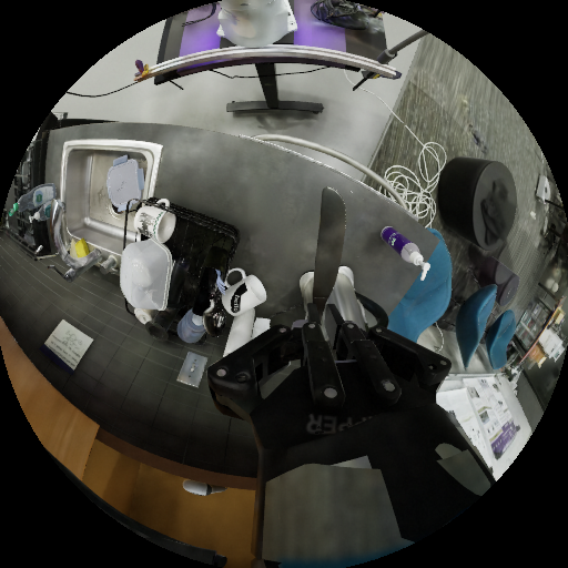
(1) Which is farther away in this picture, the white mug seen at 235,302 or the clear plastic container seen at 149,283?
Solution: The white mug
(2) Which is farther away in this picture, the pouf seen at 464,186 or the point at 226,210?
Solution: The pouf seen at 464,186
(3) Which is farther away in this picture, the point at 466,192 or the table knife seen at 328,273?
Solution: The point at 466,192
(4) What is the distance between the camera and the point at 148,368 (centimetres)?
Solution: 45.1 cm
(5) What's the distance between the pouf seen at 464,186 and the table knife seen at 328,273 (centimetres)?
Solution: 155.3 cm
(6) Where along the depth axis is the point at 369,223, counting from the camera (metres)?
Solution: 0.505 m
